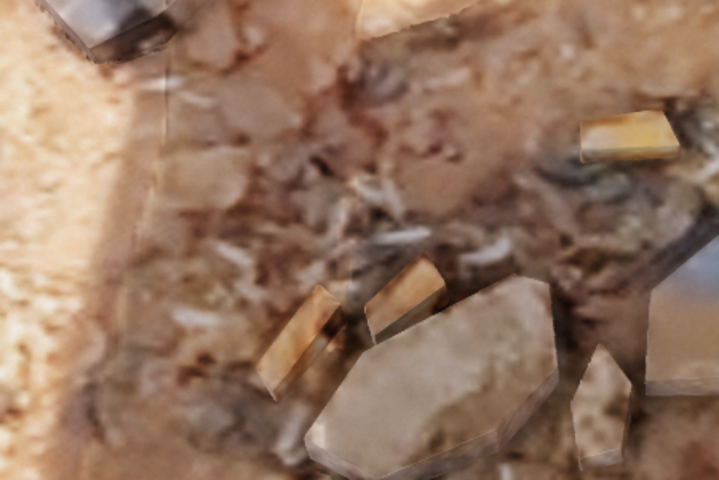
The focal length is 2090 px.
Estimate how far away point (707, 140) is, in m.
0.491
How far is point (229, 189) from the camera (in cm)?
49.0
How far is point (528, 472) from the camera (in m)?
0.452
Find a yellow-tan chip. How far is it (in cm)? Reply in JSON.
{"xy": [611, 132], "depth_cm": 48.8}
